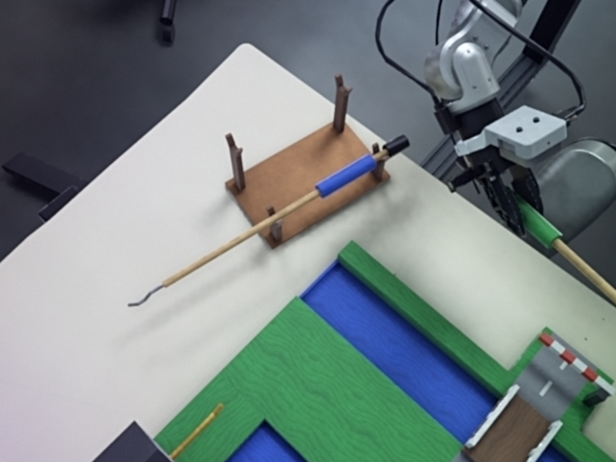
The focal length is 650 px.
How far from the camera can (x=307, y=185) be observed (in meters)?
0.838

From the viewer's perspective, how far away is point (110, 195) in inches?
32.73

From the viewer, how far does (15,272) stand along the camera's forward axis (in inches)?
30.89

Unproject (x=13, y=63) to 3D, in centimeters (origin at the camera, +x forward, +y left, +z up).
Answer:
(188.2, 84.8, 48.1)

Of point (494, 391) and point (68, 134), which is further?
point (68, 134)

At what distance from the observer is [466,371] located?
29.09 inches

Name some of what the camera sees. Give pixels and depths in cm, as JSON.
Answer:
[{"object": "boat hook", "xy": [341, 181], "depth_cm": 78.3}, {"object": "rod", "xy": [532, 225], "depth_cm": 64.9}]

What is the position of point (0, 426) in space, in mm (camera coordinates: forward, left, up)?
(709, 334, -213)

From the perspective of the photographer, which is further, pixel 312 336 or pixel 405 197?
pixel 405 197

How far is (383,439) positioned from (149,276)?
33.3 cm

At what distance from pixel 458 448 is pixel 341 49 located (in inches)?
57.84

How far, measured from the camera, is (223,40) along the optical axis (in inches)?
76.25

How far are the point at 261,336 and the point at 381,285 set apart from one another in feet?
0.497

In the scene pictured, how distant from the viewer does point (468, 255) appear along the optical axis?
2.654 ft

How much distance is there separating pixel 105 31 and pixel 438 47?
5.081ft

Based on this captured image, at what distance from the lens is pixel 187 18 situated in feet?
6.459

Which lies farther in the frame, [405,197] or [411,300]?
[405,197]

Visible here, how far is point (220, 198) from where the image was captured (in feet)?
2.734
